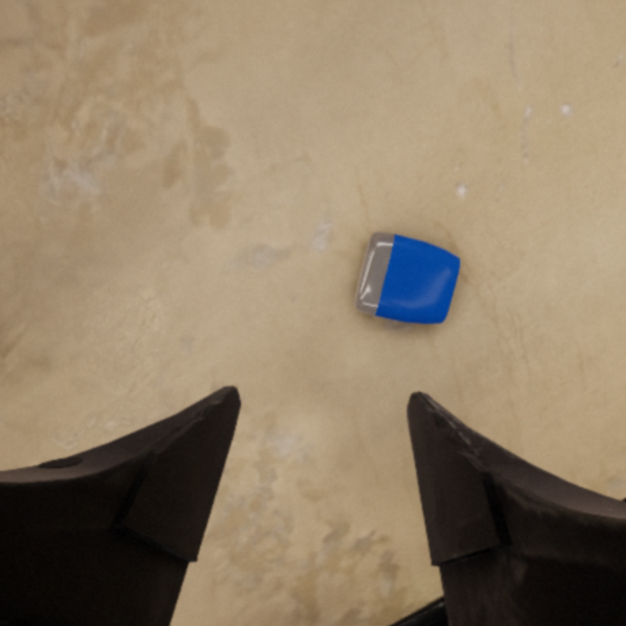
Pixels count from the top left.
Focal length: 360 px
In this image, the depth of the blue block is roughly 0.198 m.
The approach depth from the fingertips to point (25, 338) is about 0.061 m.
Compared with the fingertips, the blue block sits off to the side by 0.046 m right.
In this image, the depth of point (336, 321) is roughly 0.224 m.
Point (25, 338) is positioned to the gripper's left.
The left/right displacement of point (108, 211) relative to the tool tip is 0.137 m left.
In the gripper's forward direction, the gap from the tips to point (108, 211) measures 0.111 m.
